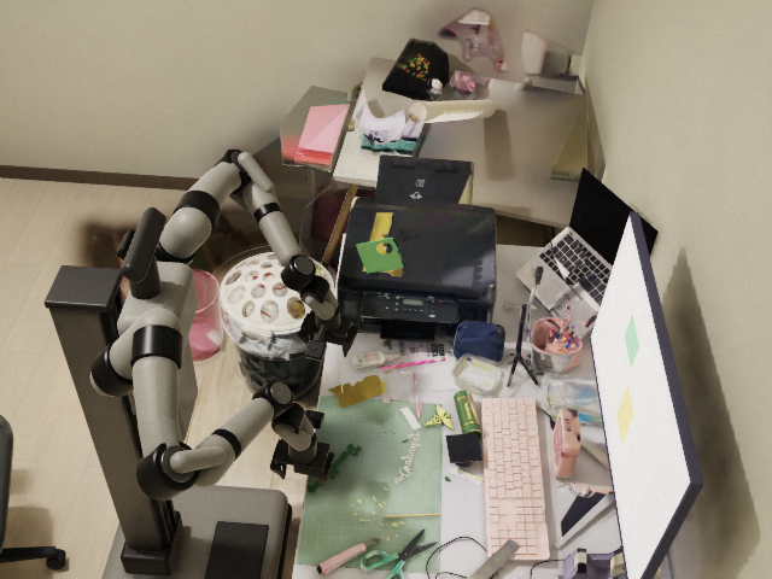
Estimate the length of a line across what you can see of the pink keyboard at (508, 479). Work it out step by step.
True size: about 13.0 cm
Edges: (484, 481), (542, 478)
Apparent size = sqrt((542 - 484)^2 + (481 - 478)^2) = 58 px
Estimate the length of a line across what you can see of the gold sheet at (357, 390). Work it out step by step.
True size: about 11.5 cm
Edges: (337, 397), (379, 383)
Apparent size = sqrt((379 - 337)^2 + (397 - 383)^2) = 44 px
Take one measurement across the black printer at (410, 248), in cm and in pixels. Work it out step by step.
True size: about 39.5 cm
Edges: (343, 243), (495, 256)
Apparent size = sqrt((495 - 343)^2 + (256 - 243)^2) = 153 px
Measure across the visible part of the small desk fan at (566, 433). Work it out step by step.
True size: about 16.1 cm
Edges: (566, 407), (566, 477)
Apparent size = 477 - 407 = 70 px
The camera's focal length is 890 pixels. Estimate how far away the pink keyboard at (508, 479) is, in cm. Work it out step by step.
Depth = focal length * true size / apparent size = 890 * 13.0 / 58 = 199.5 cm
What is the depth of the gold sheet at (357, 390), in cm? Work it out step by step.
Depth = focal length * true size / apparent size = 890 * 11.5 / 44 = 232.6 cm
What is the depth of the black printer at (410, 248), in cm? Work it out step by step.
Depth = focal length * true size / apparent size = 890 * 39.5 / 153 = 229.8 cm
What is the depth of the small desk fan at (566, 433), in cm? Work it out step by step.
Depth = focal length * true size / apparent size = 890 * 16.1 / 70 = 204.7 cm
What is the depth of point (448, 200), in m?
2.48
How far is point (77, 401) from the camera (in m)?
3.09
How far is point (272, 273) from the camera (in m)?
2.88
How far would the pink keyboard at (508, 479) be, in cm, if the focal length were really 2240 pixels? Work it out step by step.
Depth = focal length * true size / apparent size = 2240 * 13.0 / 58 = 502.1 cm
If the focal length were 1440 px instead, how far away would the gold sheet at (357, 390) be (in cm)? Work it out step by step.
Depth = focal length * true size / apparent size = 1440 * 11.5 / 44 = 376.4 cm
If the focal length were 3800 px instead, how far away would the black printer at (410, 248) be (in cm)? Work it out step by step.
Depth = focal length * true size / apparent size = 3800 * 39.5 / 153 = 981.0 cm
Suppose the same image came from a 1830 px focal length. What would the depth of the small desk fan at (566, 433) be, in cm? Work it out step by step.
Depth = focal length * true size / apparent size = 1830 * 16.1 / 70 = 420.9 cm
